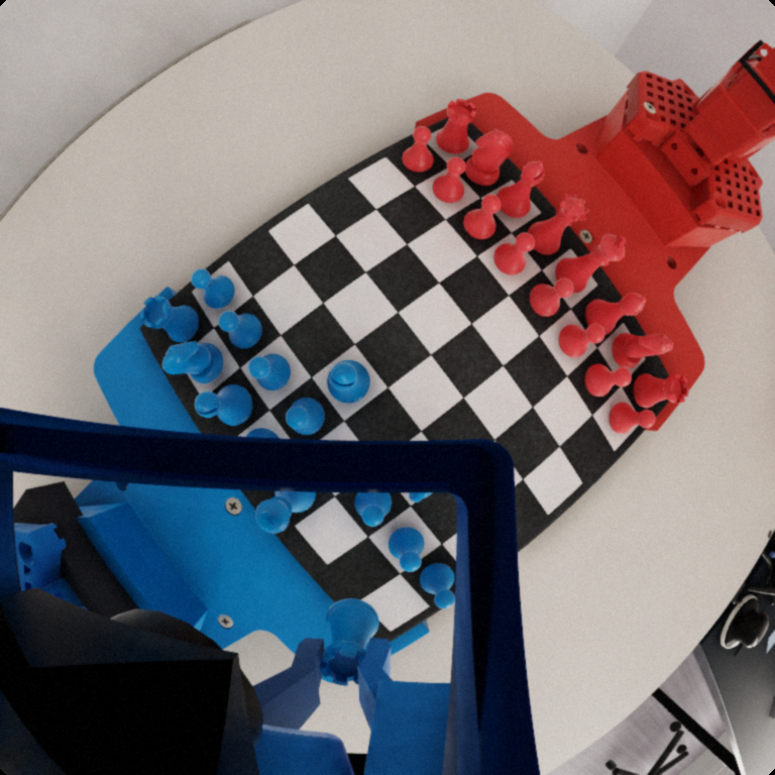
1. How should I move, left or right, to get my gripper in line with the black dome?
Right
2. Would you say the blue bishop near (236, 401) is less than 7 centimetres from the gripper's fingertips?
Nope
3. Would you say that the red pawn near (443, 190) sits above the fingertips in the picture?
Yep
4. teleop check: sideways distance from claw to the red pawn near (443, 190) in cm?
Right 2.7 centimetres
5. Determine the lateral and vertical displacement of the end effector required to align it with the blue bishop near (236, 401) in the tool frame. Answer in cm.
Left 5.5 centimetres, up 6.6 centimetres
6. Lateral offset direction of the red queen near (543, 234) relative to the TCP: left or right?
Right
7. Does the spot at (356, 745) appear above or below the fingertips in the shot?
Below
